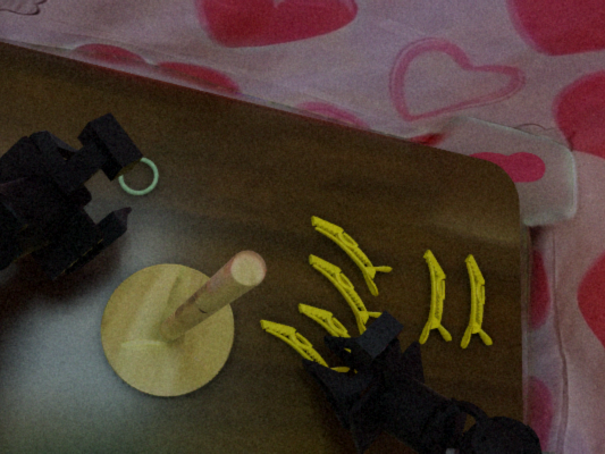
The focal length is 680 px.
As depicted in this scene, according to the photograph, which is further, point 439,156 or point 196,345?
point 439,156

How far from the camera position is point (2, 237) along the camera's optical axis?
1.614 ft

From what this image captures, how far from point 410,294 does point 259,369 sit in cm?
20.4

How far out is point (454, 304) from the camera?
2.682 feet

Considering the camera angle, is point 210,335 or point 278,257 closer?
point 210,335

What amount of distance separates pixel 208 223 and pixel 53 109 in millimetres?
201

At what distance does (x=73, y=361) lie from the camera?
2.192 feet

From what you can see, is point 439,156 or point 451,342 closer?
point 451,342

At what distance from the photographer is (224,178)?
76.5 cm

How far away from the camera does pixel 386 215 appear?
32.22 inches

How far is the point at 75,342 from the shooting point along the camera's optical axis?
0.67 m

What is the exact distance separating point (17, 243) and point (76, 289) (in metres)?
0.20

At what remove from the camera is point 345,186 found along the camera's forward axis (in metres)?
0.81

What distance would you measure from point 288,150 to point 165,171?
14.8 centimetres

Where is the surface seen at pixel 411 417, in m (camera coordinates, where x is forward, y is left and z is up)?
(0.603, -0.097, -0.170)

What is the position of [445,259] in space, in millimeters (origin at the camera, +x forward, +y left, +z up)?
(829, -176, -40)

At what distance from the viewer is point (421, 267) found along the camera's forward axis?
0.82 m
